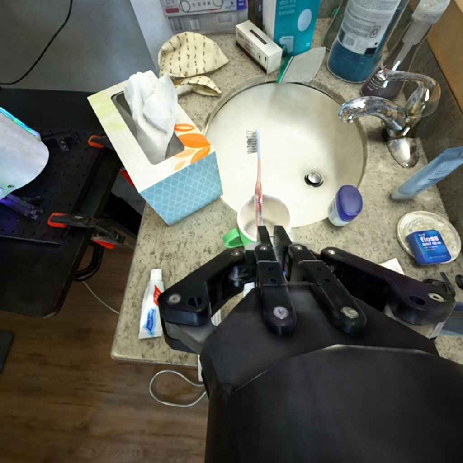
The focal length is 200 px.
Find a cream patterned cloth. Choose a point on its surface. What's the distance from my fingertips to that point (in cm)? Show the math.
Where the fingertips would meet: pixel (269, 235), depth ≈ 17.5 cm
Cream patterned cloth: pixel (182, 63), depth ≈ 47.7 cm
Ahead = object depth - fingertip depth = 47.7 - 17.5 = 30.2 cm
Right of the fingertips ≈ -14.7 cm
Down from the fingertips ≈ -39.9 cm
Total distance = sqrt(ahead^2 + right^2 + down^2) = sqrt(30.2^2 + (-14.7)^2 + (-39.9)^2) = 52.2 cm
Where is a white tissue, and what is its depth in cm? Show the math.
Position in the image: (160, 123)
Edges: (142, 73), (168, 142)
Span in the image = sqrt((168 - 142)^2 + (142 - 73)^2) = 74 px
Physical span ≈ 10.8 cm
Distance = focal length * physical span / span in the image = 200 * 10.8 / 74 = 29.2 cm
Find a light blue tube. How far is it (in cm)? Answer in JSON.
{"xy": [418, 181], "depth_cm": 31.4}
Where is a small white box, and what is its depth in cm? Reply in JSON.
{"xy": [257, 44], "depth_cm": 49.7}
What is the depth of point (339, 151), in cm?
55.0
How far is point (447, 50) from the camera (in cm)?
36.2
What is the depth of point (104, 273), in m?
1.240
